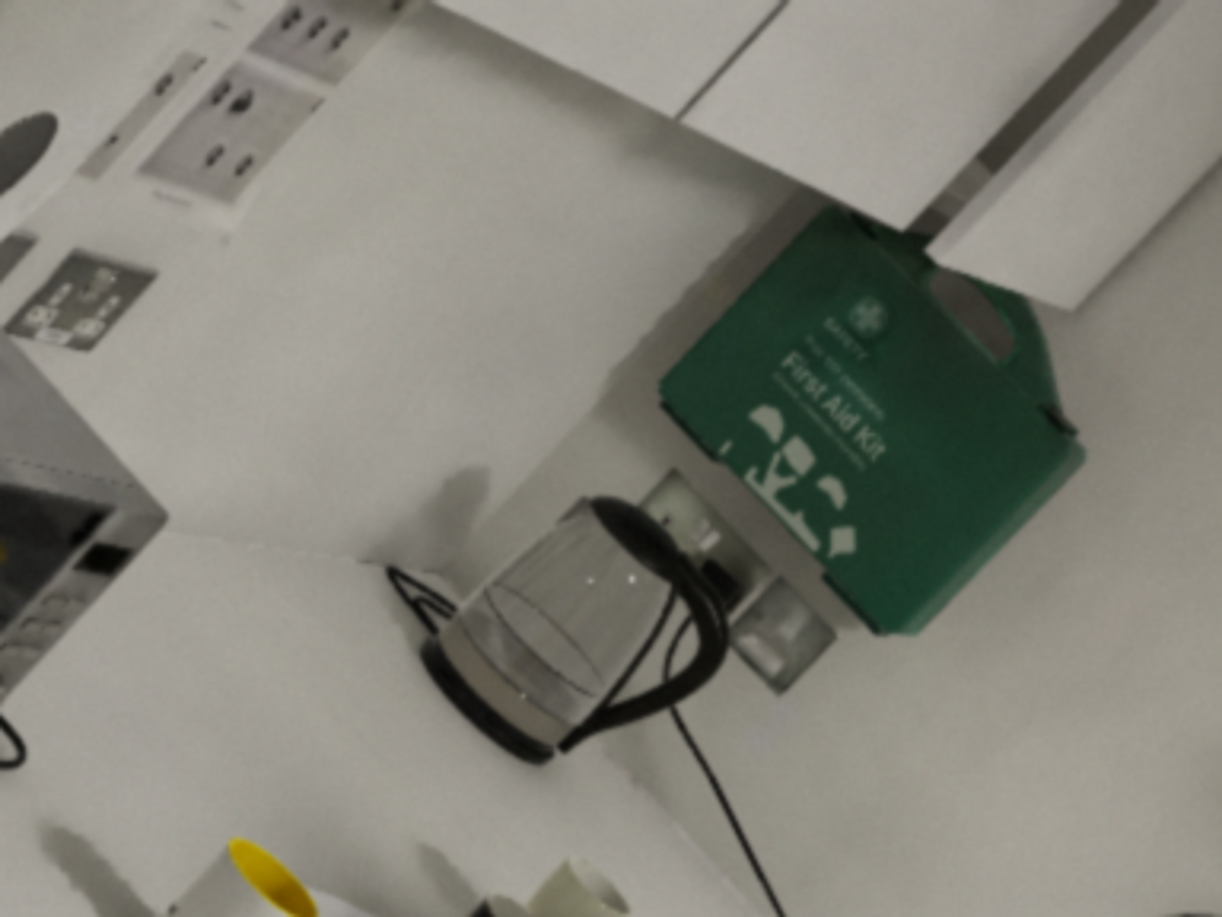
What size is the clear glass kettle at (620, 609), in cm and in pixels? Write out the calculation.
Actual span ~ 23.1 cm
Endpoints: (499, 715), (686, 552)
Span in the image = sqrt((686 - 499)**2 + (715 - 552)**2) = 248 px
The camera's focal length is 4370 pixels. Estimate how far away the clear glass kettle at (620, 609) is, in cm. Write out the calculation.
Depth = focal length * actual span / span in the image = 4370 * 23.1 / 248 = 407.0 cm
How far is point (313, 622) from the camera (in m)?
3.923
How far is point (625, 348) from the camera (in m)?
4.291
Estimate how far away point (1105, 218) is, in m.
3.983
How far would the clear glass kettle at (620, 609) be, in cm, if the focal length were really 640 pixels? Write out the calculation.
Depth = focal length * actual span / span in the image = 640 * 23.1 / 248 = 59.6 cm
